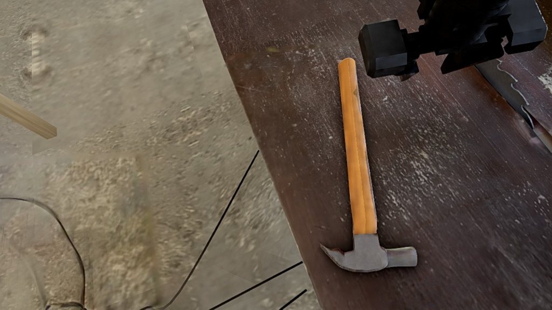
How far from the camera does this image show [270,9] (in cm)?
68.0

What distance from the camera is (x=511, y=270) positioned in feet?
1.27

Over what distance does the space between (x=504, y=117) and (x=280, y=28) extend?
43.8 centimetres

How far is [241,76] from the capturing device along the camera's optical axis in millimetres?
605

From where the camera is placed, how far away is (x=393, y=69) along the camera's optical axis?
340 millimetres

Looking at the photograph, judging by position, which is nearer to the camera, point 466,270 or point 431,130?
point 466,270

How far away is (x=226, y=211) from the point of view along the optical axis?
1.27 metres

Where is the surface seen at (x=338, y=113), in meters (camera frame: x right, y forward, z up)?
(0.107, 0.531, 0.071)

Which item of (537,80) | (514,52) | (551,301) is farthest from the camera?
(537,80)

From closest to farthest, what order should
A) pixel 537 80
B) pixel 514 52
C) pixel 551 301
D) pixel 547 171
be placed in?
pixel 514 52, pixel 551 301, pixel 547 171, pixel 537 80

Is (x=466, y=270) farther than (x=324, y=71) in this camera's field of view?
No

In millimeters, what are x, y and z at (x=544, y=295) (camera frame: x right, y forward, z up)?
(323, 370, -169)

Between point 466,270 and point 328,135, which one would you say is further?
point 328,135

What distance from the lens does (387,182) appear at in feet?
1.52

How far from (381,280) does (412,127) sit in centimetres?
24.4

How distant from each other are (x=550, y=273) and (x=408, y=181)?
19.3 centimetres

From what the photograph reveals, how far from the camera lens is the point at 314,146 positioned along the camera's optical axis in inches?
20.07

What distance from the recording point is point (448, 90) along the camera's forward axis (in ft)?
1.69

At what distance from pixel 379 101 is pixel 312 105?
11.4cm

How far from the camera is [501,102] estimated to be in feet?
1.61

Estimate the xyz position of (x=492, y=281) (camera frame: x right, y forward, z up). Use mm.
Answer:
(271, 384, -159)

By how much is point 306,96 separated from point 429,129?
212 mm

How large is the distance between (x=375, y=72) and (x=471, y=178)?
23.6 cm
